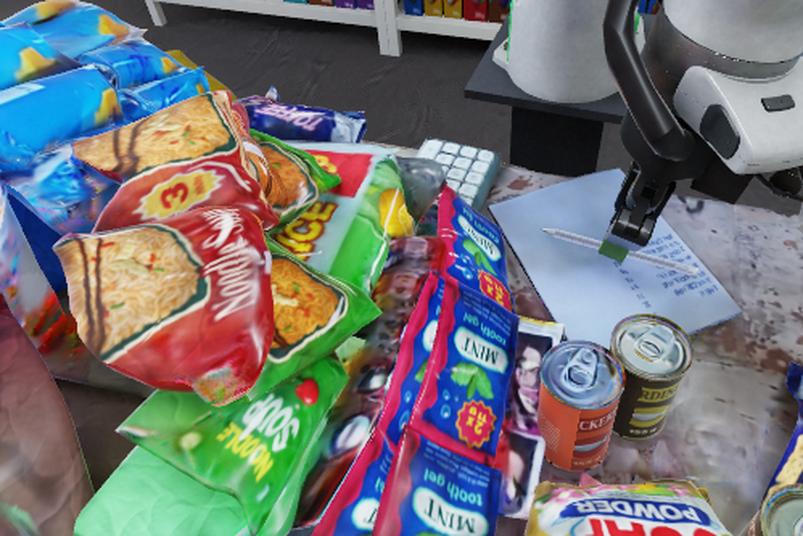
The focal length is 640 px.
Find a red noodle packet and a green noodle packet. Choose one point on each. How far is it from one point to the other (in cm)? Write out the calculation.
Red noodle packet: pixel (218, 311), depth ~ 34.9 cm
Green noodle packet: pixel (214, 449), depth ~ 34.7 cm
Gap across the image ~ 7.5 cm
Depth gap = 34.9 - 34.7 = 0.2 cm
Total distance = sqrt(gap across the image**2 + depth gap**2) = sqrt(7.5**2 + 0.2**2) = 7.5 cm
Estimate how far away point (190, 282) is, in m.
0.355
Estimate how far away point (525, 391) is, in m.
0.476
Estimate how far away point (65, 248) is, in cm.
38.5
